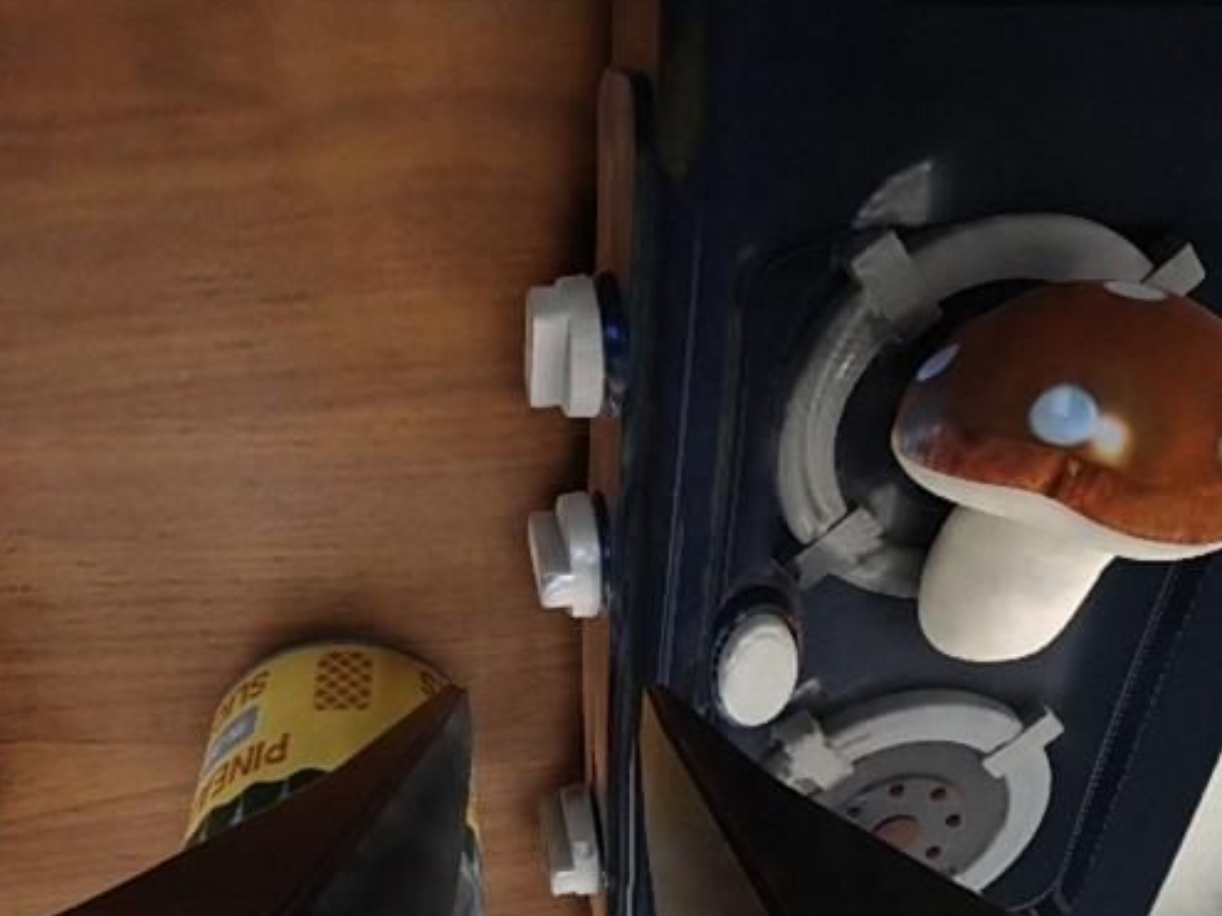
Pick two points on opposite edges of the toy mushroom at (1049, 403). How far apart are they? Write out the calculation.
Actual span ≈ 4.1 cm
Edge pixels: (997, 307), (1132, 557)
Span in the image = √((1132 - 997)² + (557 - 307)²) = 284 px
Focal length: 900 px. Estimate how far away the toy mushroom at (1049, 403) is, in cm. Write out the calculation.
Distance = focal length × actual span / span in the image = 900 × 4.1 / 284 = 13.0 cm
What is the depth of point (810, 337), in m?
0.158
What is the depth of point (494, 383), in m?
0.200
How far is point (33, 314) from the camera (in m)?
0.178
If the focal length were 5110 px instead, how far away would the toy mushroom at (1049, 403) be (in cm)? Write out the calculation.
Distance = focal length × actual span / span in the image = 5110 × 4.1 / 284 = 73.8 cm
